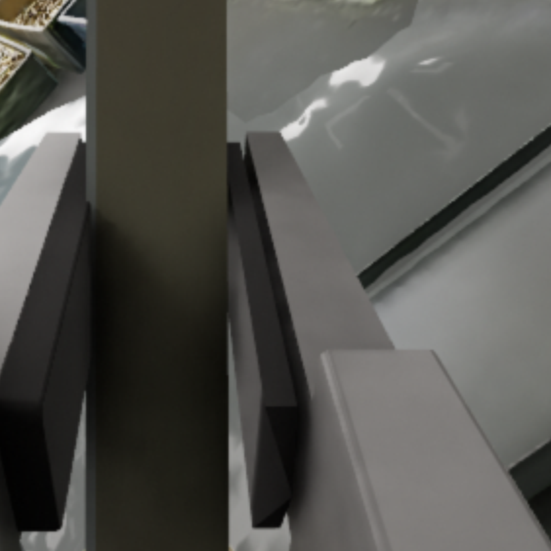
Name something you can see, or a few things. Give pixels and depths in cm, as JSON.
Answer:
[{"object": "green box", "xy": [10, 94], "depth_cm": 62.8}]

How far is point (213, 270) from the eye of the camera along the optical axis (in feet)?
0.204

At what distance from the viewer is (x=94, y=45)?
0.062m

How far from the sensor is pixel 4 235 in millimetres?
54

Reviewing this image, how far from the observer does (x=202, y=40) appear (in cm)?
6.4

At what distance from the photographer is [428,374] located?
0.037 meters

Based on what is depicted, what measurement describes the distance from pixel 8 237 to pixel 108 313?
0.012m

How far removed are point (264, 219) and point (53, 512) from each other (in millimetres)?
32

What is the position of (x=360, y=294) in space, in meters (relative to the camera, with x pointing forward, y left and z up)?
(0.051, -0.006, -0.001)

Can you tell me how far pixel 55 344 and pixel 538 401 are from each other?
202 mm

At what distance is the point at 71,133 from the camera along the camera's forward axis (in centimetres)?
7.4

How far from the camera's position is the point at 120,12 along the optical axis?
6.3 cm

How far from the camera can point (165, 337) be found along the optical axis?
0.061 m

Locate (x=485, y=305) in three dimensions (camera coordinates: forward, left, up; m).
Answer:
(0.267, -0.079, -0.012)
